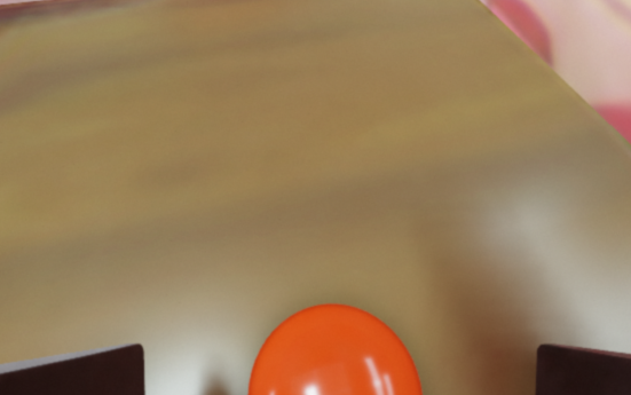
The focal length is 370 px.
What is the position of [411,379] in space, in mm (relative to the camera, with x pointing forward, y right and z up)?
(84, 22, -42)

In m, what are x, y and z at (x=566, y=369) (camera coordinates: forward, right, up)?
(0.058, 0.039, -0.027)

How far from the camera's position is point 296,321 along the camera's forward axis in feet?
0.301

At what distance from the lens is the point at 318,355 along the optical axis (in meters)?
0.083

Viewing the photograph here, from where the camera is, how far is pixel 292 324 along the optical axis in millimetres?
91

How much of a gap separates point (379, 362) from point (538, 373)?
0.031 m

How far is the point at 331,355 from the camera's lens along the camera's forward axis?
3.28 inches

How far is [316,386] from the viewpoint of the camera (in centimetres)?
7.9

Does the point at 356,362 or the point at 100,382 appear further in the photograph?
the point at 356,362

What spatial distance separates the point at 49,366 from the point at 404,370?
0.228 ft

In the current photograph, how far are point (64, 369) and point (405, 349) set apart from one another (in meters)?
0.071

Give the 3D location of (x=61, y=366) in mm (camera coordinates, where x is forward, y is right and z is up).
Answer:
(44, -30, -21)

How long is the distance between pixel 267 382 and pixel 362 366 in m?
0.021

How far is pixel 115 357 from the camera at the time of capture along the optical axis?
0.055 metres

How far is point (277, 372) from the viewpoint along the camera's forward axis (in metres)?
0.083

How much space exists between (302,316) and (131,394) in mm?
42

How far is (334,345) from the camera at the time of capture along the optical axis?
0.085 m

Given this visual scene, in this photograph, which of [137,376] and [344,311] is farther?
[344,311]

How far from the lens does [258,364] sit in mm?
87

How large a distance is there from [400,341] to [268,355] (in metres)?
0.032

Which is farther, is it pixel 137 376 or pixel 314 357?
pixel 314 357
